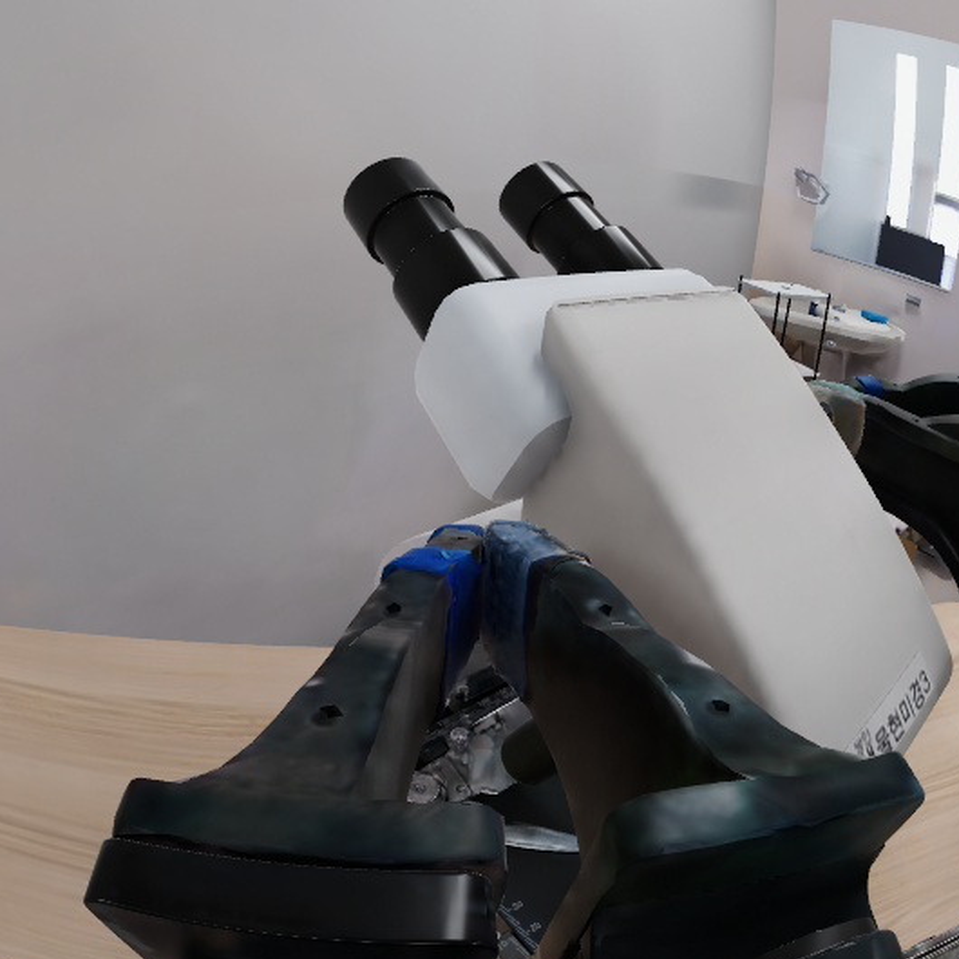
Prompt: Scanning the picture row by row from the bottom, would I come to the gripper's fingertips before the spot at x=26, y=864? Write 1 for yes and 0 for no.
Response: 0.

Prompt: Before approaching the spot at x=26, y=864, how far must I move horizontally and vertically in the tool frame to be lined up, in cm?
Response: Move the gripper 30.0 centimetres left and 31.9 centimetres down.

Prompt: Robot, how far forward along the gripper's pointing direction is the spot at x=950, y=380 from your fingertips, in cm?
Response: Approx. 4.8 centimetres.

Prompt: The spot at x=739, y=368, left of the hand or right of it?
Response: That's right.

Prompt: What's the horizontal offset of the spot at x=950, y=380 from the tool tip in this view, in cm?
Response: It comes to 16.4 centimetres right.

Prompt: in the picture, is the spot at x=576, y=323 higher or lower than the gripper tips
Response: The spot at x=576, y=323 is higher in the picture.

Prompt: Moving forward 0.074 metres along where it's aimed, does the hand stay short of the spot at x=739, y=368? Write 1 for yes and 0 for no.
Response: 0

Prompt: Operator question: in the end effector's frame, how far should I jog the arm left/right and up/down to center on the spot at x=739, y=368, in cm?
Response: Move 6.7 centimetres right and 2.5 centimetres up.

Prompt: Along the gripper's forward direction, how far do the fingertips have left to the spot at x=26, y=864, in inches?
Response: About 1.1 inches along the axis.

